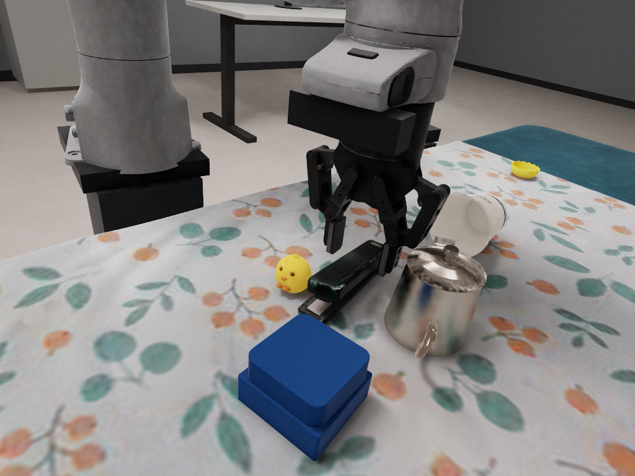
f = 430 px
distance from camera to the blue square block at <333, 382>: 27.5 cm
Euclidean distance the pitcher lid at <449, 262> to the black stapler at <345, 271>: 9.4 cm
camera-nearest of the silver metal pitcher at <438, 321> and the yellow toy bird at <289, 266>: the silver metal pitcher
shallower of pixel <186, 436> and the pitcher lid at <449, 262>: pixel <186, 436>
depth difference (pixel <57, 284> farther than pixel <186, 367>): 6.5 cm
the black stapler at <345, 271> z-depth: 39.3 cm
depth at pixel <444, 180>: 71.1 cm
nearer to lens (pixel <490, 358> / pixel <521, 127>): pixel <490, 358>
